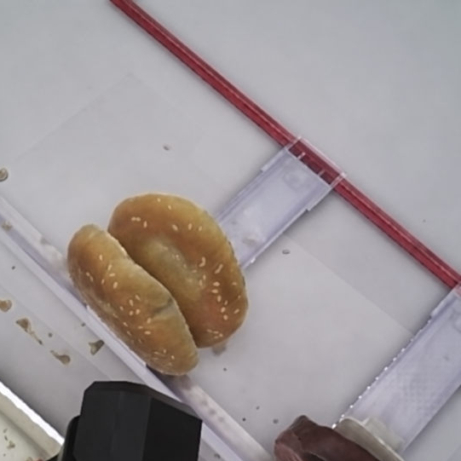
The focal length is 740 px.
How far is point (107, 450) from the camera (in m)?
0.286
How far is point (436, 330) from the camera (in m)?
0.423
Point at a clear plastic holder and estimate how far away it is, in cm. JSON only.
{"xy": [256, 227], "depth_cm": 44.0}
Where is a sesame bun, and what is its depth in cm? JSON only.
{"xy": [147, 327], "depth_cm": 33.8}
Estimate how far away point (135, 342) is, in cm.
35.1
